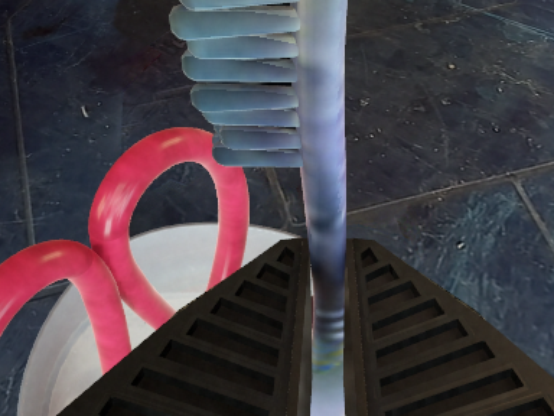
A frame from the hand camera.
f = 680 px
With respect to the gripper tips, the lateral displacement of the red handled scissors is 63 mm left.
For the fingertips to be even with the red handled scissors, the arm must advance 23 mm.
